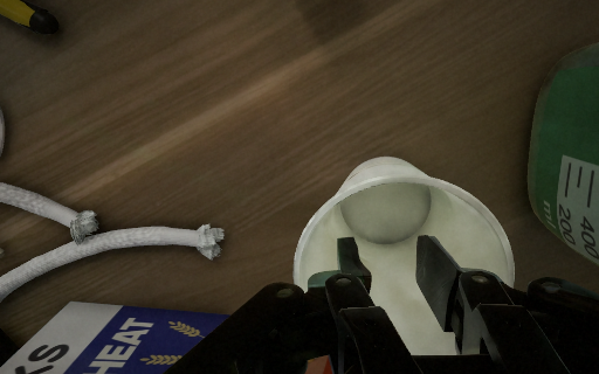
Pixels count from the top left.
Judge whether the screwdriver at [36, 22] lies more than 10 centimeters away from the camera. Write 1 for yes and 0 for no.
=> 1
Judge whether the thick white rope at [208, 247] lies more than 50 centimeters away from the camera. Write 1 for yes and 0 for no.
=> 0
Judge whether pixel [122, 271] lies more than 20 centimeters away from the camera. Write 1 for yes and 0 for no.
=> 1
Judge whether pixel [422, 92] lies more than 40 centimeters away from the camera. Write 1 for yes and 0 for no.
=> 0
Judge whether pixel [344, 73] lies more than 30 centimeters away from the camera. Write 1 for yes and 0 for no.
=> 0
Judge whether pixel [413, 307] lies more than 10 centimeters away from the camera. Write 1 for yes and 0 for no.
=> 1
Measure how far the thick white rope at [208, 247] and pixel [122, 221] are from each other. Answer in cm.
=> 6.6 centimeters
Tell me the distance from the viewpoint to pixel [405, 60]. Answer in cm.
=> 24.8 centimeters
